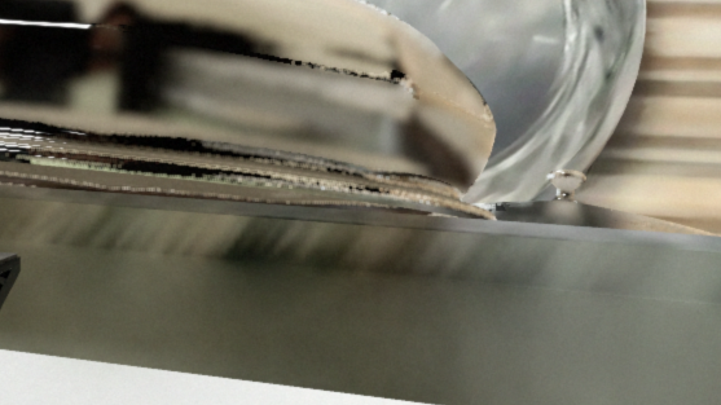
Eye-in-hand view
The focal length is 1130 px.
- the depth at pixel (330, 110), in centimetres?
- Estimated at 19.9cm.
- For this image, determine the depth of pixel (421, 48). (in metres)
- That's 0.226m.
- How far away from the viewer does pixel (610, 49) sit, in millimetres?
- Pixel (610, 49) sits about 669mm away.
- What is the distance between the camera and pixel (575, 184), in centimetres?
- That's 51.6cm.
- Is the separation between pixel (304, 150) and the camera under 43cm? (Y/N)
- Y
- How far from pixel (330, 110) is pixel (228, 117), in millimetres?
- Roughly 19mm in a straight line.
